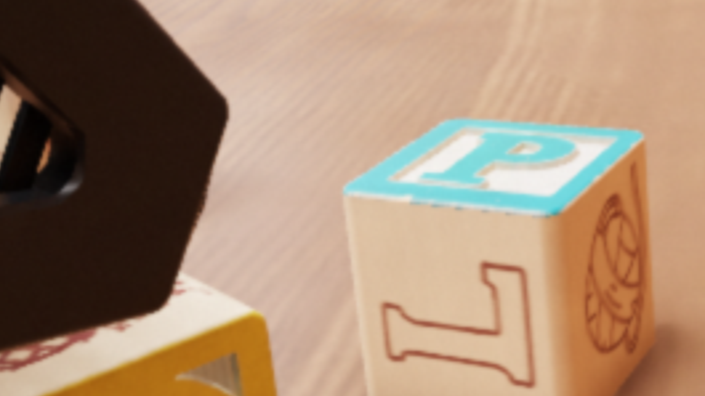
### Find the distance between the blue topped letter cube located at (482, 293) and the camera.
0.162 m

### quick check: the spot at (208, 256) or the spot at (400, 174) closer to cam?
the spot at (400, 174)

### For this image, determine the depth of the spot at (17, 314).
0.096 m

